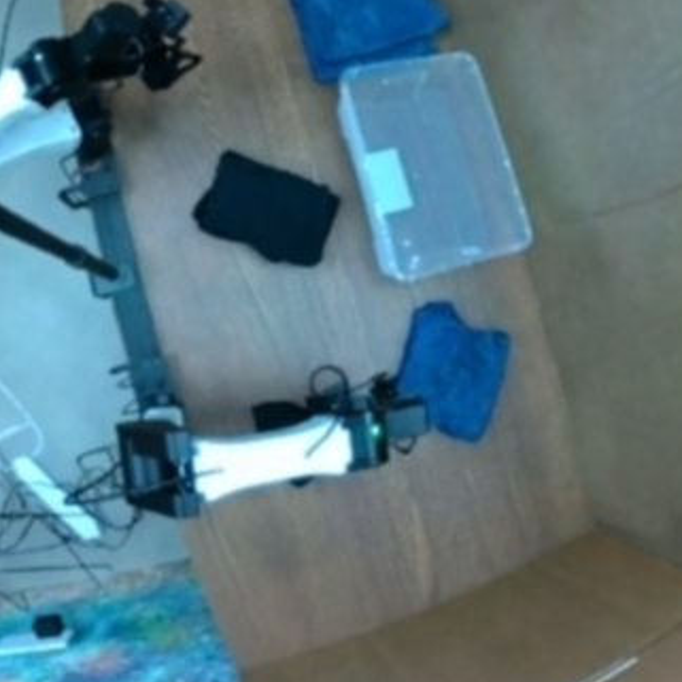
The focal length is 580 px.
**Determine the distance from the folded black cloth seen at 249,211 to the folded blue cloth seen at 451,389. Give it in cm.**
49.5

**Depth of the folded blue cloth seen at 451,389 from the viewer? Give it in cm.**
108.4

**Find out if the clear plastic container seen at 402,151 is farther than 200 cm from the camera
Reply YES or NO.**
NO.

